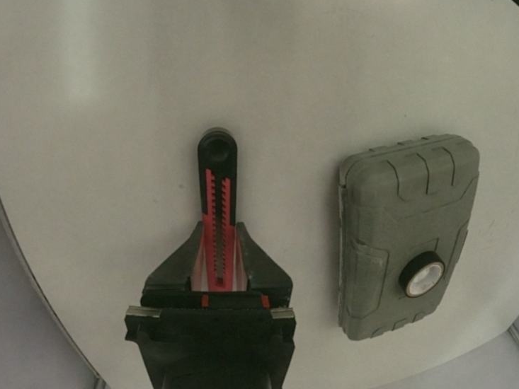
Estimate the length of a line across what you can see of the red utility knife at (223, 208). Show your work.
True size ~ 2.4 cm
Edge pixels: (201, 208), (236, 208)
Apparent size = 236 - 201 = 35 px
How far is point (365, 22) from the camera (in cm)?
14.2
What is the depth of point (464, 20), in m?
0.127
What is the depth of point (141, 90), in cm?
16.8
